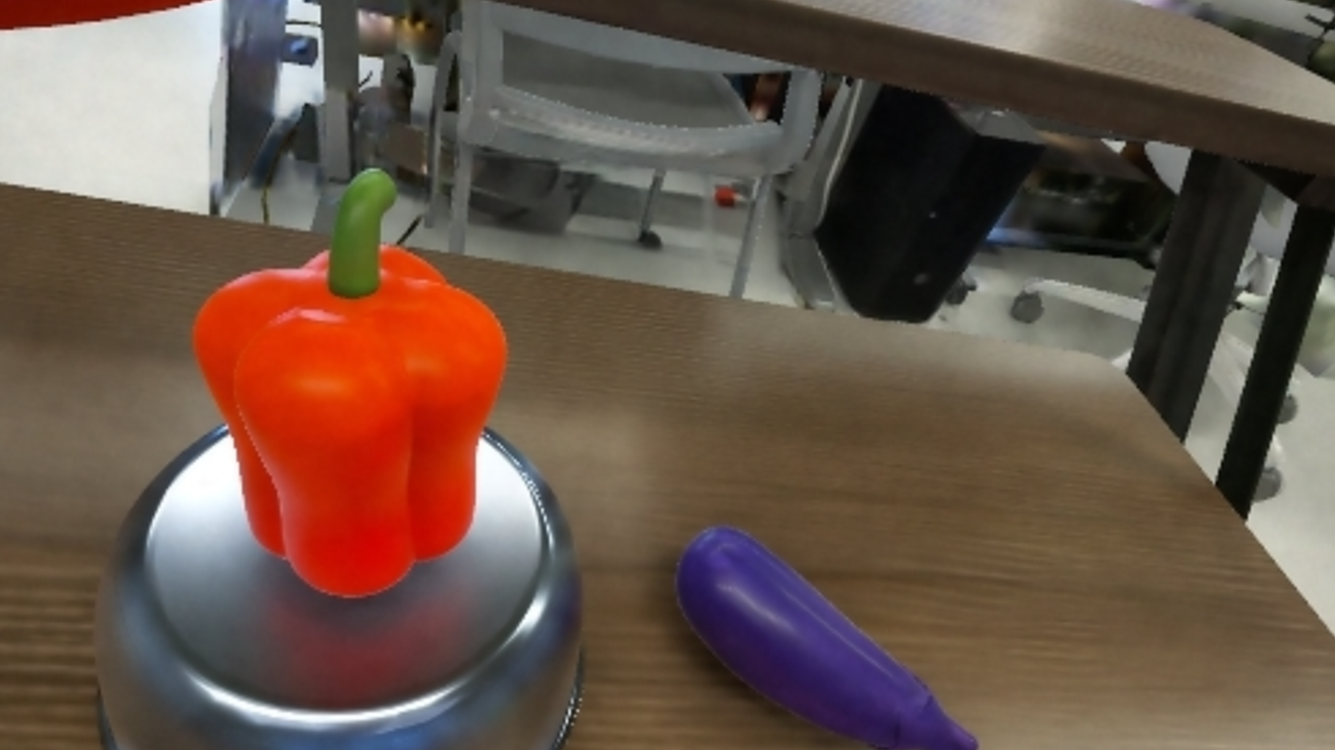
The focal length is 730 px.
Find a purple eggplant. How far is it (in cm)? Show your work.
Pixel: (795, 650)
Edges: (782, 706), (853, 624)
Span in the image = sqrt((853 - 782)**2 + (706 - 624)**2) = 108 px
Actual span ~ 2.8 cm
Distance = focal length * actual span / span in the image = 730 * 2.8 / 108 = 18.9 cm
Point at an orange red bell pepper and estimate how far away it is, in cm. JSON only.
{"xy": [395, 389], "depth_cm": 10.8}
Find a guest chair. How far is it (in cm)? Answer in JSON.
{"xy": [569, 93], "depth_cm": 114.0}
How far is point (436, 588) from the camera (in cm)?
14.8
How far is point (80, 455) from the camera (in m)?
0.210
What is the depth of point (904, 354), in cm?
33.1
